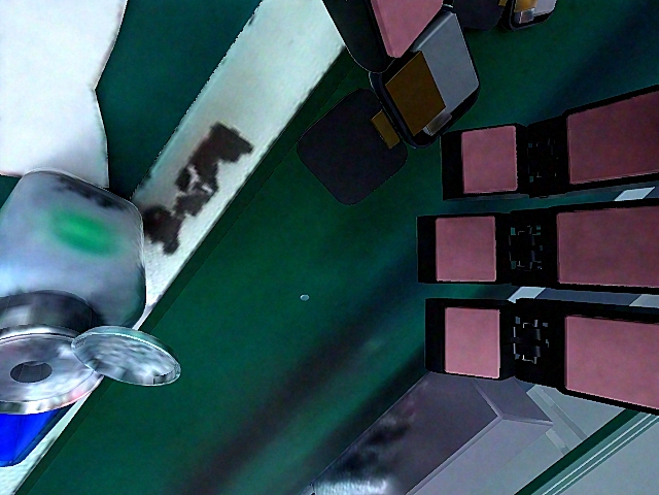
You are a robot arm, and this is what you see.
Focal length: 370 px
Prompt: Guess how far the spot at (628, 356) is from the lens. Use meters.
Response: The camera is 0.106 m from the spot at (628, 356).

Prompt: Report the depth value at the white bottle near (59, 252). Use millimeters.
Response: It's roughly 125 mm from the lens.

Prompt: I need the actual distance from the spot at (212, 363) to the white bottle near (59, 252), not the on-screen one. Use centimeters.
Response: I get 18.0 cm.

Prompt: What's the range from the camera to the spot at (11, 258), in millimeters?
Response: Estimated at 115 mm.

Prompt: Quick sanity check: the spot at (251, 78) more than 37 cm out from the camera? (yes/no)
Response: no

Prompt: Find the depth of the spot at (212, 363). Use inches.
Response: 11.1 in from the camera.

